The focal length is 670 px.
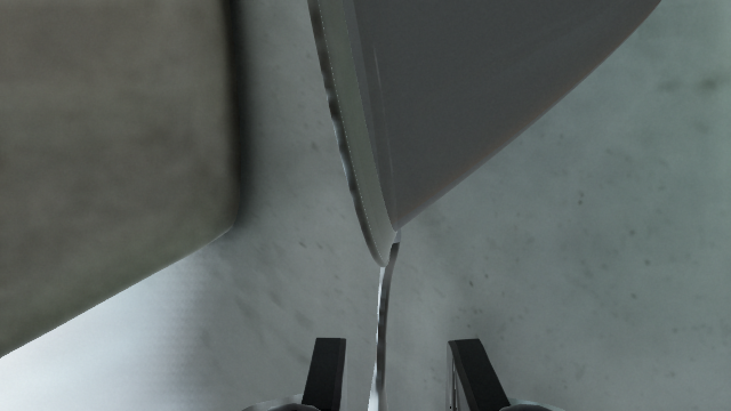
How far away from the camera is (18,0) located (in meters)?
0.148

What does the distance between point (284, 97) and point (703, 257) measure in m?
0.121

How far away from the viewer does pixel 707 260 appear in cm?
13.8

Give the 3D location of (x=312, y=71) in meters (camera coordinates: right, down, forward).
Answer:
(-0.015, -0.039, 0.193)

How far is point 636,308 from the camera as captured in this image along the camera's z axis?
149 millimetres

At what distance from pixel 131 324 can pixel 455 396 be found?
7.55 inches

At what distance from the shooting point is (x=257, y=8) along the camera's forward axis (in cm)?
20.1

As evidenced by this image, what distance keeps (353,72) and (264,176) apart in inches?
5.06

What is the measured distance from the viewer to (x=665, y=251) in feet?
0.467

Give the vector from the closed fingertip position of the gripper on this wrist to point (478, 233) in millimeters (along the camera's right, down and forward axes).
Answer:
(21, -33, 21)

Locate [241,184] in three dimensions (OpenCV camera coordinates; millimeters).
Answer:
(-41, -7, 222)

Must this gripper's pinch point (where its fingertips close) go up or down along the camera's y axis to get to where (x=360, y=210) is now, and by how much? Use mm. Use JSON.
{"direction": "up", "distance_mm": 39}

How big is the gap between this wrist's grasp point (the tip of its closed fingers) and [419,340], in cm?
4.0

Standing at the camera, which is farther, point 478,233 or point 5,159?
point 478,233

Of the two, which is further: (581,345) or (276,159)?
(276,159)

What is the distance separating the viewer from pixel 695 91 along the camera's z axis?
0.133 meters

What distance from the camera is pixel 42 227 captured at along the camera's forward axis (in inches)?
6.30

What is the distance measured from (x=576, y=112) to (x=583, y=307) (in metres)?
0.046

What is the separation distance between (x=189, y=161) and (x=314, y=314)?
6.2 cm

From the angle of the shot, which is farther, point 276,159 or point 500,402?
point 276,159

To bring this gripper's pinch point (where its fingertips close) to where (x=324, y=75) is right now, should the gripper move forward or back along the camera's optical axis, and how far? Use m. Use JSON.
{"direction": "back", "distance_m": 0.065}

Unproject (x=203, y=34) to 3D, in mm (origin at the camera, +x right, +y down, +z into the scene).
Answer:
(-47, -50, 196)

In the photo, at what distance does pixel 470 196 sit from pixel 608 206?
35 mm

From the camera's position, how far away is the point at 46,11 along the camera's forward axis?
154 mm

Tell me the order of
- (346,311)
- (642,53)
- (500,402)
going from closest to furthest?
(500,402), (642,53), (346,311)

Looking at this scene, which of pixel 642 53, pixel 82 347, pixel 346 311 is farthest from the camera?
pixel 82 347

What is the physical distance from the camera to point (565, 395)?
0.164 m
